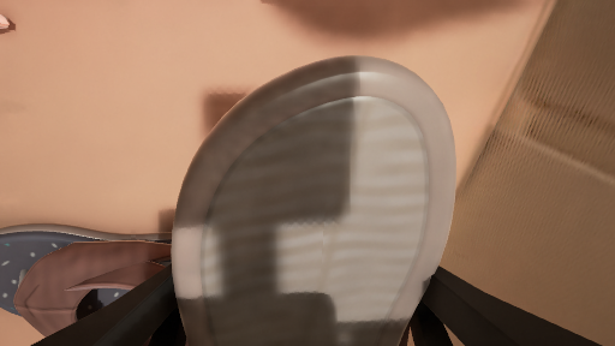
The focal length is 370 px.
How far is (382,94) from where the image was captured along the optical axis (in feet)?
0.242

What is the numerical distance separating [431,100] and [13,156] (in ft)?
0.685

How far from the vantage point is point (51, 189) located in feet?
0.649

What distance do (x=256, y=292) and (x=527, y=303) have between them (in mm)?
162

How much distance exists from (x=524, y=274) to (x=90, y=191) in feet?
0.776

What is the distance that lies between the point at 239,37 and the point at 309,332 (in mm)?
142

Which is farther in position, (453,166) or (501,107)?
(501,107)

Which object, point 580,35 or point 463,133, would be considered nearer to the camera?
point 580,35

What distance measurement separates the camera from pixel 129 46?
0.175 metres

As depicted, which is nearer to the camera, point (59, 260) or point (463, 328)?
point (463, 328)

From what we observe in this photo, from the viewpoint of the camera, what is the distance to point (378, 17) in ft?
0.616

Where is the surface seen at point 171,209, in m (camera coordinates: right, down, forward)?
(-0.080, 0.021, 0.215)

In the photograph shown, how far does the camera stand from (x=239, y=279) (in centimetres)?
8.7

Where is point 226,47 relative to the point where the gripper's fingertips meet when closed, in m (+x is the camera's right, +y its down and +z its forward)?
(-0.037, -0.093, 0.066)

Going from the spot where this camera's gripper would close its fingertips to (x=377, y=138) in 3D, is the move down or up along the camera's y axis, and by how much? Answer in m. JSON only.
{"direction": "up", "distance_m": 0.038}

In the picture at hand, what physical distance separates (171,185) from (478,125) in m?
0.187

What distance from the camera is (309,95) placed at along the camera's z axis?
0.073 m

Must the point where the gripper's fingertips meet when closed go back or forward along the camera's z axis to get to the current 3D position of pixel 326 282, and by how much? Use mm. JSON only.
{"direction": "back", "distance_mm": 26}

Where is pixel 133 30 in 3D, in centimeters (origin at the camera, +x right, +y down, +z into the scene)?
(-8.1, -6.7, 17.2)

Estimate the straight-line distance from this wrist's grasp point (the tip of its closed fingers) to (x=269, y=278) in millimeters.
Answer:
29

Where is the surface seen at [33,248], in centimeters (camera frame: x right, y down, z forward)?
(-14.7, 4.0, 19.7)

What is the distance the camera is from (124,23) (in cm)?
17.0

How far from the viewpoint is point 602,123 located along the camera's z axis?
16.8 cm

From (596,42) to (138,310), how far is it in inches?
8.65

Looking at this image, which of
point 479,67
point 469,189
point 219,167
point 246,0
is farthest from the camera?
point 469,189

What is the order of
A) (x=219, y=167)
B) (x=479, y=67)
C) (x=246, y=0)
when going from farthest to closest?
(x=479, y=67) → (x=246, y=0) → (x=219, y=167)

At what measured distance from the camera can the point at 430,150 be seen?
0.259 feet
